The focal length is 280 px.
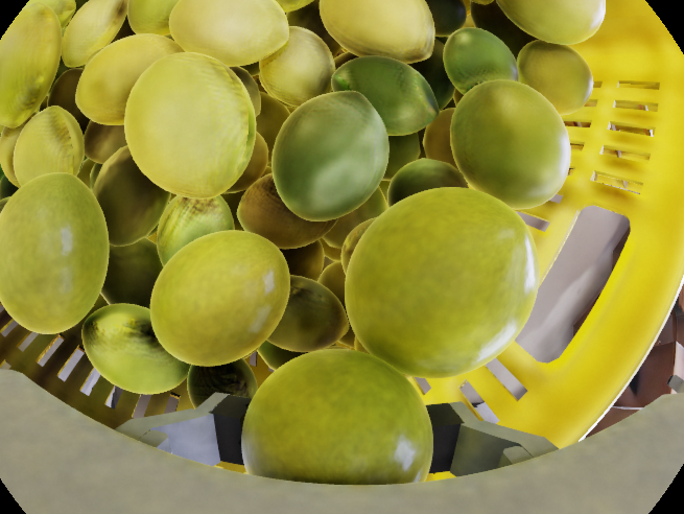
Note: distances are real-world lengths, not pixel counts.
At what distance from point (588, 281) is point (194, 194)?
0.730m

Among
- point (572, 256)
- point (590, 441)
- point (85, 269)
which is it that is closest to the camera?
point (590, 441)

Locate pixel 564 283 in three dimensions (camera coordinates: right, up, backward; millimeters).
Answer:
(446, -52, -430)

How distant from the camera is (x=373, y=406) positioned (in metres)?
0.050

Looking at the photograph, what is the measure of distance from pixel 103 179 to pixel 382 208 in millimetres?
150

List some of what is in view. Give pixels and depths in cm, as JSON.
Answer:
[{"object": "round yellow-green fruit", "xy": [420, 289], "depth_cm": 5.9}, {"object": "round green fruit", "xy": [508, 155], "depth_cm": 8.1}]

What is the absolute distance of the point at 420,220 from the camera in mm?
64

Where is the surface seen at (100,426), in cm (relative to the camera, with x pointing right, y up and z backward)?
(-4.7, -3.3, -3.2)

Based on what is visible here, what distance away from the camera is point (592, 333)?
6.9cm

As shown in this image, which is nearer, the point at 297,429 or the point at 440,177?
the point at 297,429

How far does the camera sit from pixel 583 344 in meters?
0.071

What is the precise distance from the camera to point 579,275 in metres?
0.439

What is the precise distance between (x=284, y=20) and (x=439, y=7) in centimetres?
9.0

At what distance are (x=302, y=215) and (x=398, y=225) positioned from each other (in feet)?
0.151

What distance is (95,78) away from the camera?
0.206 feet

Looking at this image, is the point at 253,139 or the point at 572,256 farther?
the point at 572,256

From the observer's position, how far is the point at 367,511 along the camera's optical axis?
25mm

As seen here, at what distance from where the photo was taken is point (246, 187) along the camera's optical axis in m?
0.129
